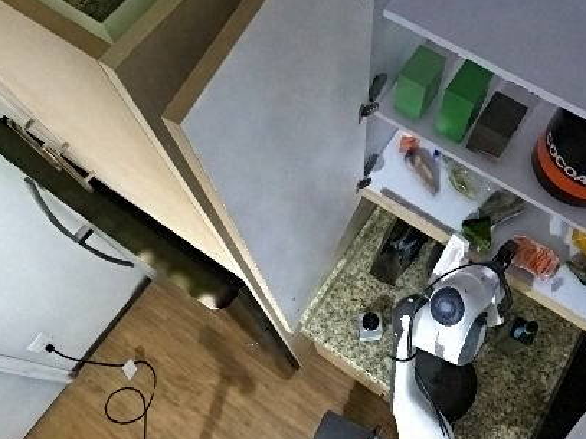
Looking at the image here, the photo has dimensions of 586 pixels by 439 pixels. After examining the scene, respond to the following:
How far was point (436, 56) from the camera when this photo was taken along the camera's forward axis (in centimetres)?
109.2

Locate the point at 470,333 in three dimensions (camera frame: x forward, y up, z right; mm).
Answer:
(1081, -214, 336)

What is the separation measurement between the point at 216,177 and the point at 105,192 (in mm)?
859

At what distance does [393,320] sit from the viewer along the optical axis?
1.17 metres

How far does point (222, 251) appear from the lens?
1031 millimetres

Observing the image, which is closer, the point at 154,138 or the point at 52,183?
the point at 154,138

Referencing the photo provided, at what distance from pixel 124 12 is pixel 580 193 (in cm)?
88.5

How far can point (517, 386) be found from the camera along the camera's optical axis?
6.246ft

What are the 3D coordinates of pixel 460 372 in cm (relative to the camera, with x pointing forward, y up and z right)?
(193.3, -51.0, 56.3)

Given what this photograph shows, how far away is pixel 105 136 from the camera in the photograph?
2.558ft

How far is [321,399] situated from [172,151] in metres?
2.40

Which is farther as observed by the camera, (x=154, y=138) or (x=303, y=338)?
(x=303, y=338)

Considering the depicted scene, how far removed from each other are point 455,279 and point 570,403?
1058mm

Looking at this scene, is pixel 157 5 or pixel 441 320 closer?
pixel 157 5

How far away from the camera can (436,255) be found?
5.947ft

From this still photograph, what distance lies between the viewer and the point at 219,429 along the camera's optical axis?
283.4 cm

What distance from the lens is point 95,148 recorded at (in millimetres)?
938

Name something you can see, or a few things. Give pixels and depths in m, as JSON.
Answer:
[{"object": "refrigerator door", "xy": [189, 277], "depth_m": 1.273}, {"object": "dark carton", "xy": [485, 141], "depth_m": 1.095}, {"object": "cabinet door", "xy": [284, 172], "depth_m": 0.785}]
